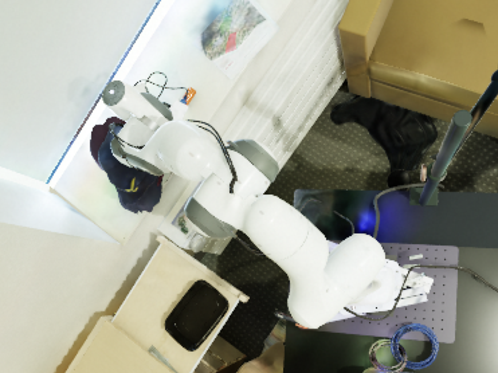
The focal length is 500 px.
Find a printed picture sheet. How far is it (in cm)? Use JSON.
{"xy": [228, 38], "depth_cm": 166.5}
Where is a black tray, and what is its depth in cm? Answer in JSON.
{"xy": [200, 309], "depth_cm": 169.2}
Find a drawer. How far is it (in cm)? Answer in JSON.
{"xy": [223, 349], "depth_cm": 218.1}
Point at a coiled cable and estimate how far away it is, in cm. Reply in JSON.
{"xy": [388, 341], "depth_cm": 148.6}
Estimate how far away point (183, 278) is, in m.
1.722
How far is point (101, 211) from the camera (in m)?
1.737
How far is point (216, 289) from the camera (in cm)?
168.8
